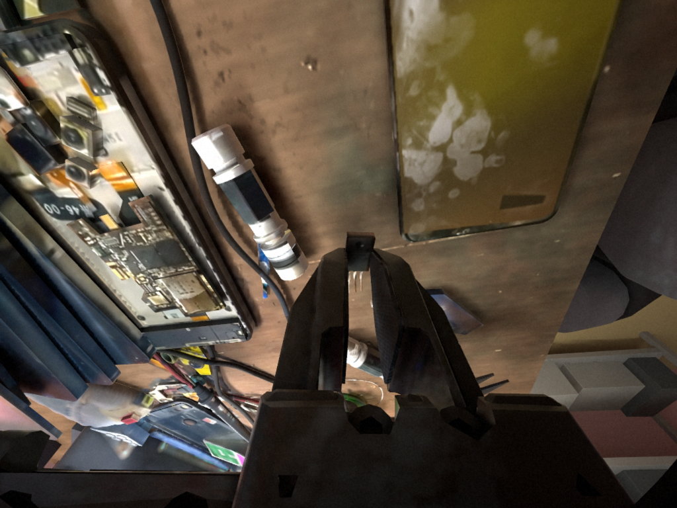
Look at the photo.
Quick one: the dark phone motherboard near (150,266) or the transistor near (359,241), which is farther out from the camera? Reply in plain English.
I'd go with the dark phone motherboard.
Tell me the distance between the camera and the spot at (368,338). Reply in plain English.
Depth: 17 centimetres.
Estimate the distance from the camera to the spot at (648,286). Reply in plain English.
The spot at (648,286) sits about 18 centimetres away.
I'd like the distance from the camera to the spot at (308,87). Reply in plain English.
The depth is 9 centimetres.
